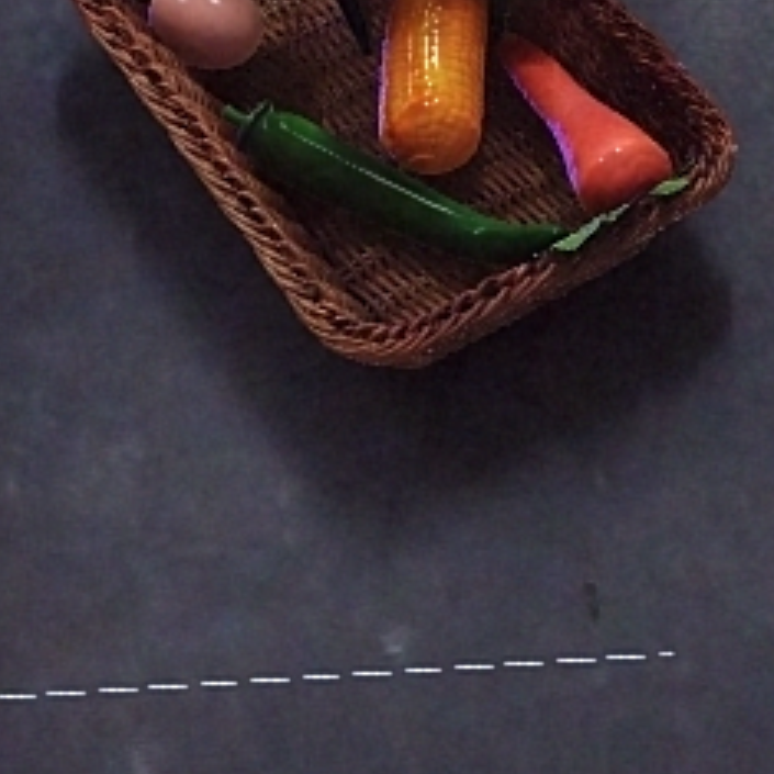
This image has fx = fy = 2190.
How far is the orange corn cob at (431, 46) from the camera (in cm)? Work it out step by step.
Physical size ≈ 4.4 cm
Endpoints: (382, 44), (483, 50)
Size in pixels = sqrt((483 - 382)^2 + (50 - 44)^2) = 101 px
Depth = focal length * physical size / size in pixels = 2190 * 4.4 / 101 = 95.4 cm
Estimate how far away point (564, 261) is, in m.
0.875
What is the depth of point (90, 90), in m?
1.007
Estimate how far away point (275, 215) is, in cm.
89.9
